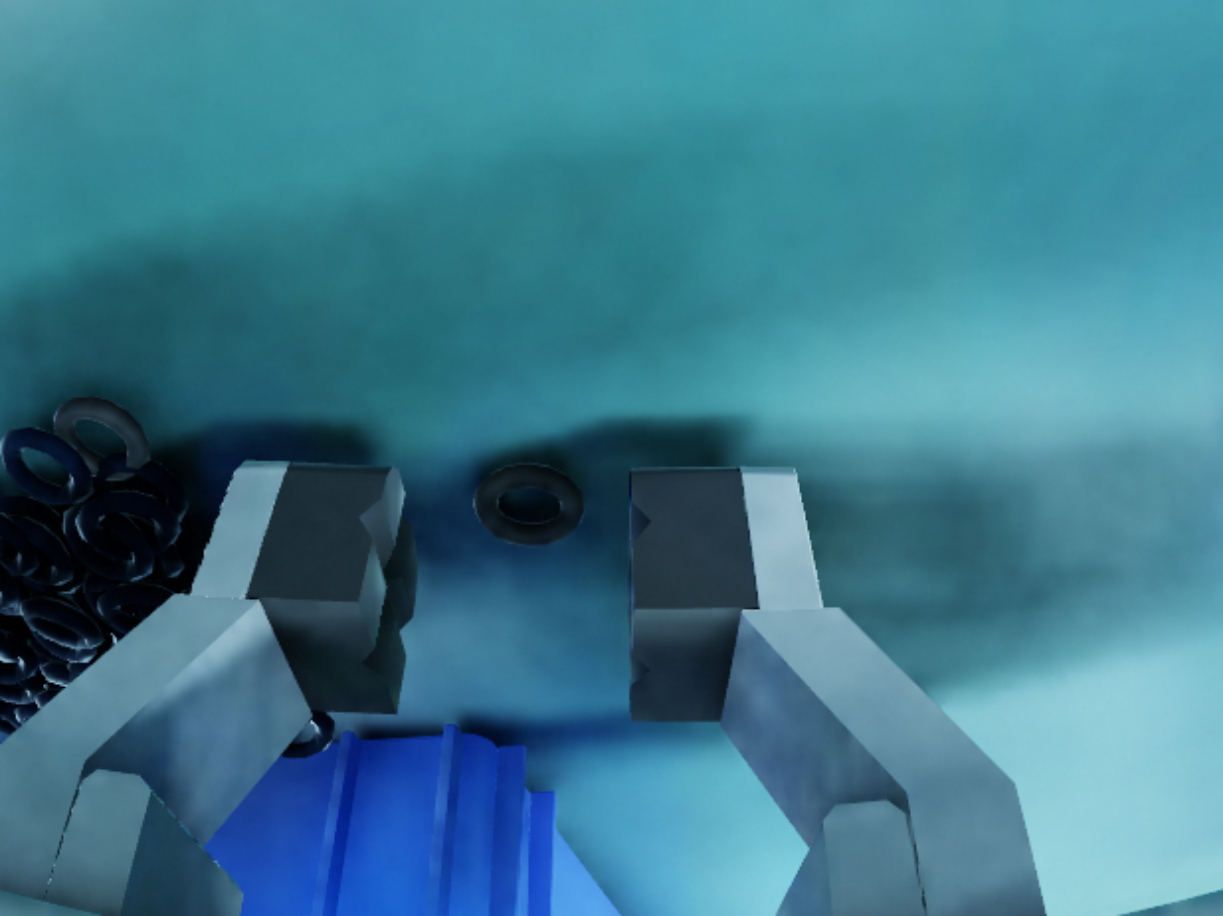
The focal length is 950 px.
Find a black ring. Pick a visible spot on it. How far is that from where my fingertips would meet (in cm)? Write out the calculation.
Where the fingertips would meet: at (518, 502), depth ≈ 8.9 cm
Black ring: at (487, 507), depth ≈ 9.4 cm
Forward = object depth - fingertip depth = 9.4 - 8.9 = 0.5 cm
Right of the fingertips ≈ -0.3 cm
Down from the fingertips ≈ 0.1 cm
Total distance = sqrt(forward^2 + right^2 + down^2) = sqrt(0.5^2 + (-0.3)^2 + 0.1^2) = 0.6 cm
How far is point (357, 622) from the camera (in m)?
0.071
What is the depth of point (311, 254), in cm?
7.9
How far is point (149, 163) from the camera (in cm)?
7.3
